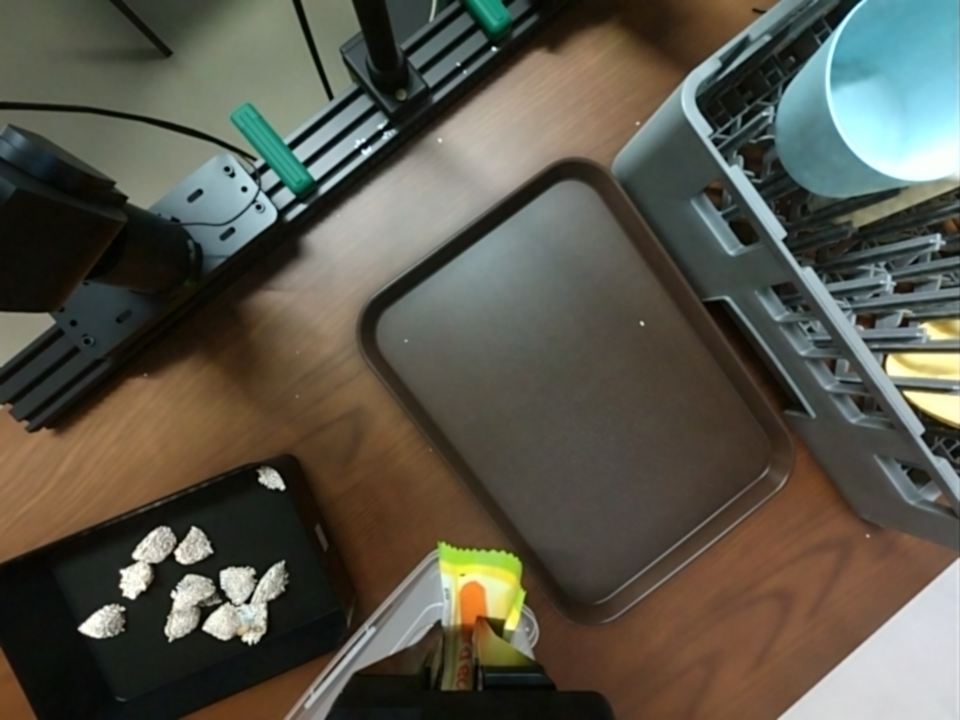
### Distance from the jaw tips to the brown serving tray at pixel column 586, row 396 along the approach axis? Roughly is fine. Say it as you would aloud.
Sixteen centimetres.

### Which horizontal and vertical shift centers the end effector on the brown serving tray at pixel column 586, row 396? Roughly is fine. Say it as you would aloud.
Twelve centimetres right, then twelve centimetres up.

